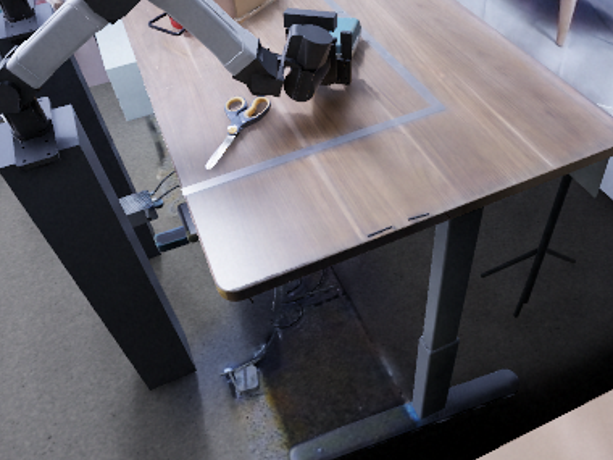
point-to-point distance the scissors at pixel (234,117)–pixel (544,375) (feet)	4
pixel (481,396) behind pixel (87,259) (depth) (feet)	1
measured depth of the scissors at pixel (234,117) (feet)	3
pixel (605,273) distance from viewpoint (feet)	6
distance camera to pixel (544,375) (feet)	5
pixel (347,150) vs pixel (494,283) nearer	pixel (347,150)
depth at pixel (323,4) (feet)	4
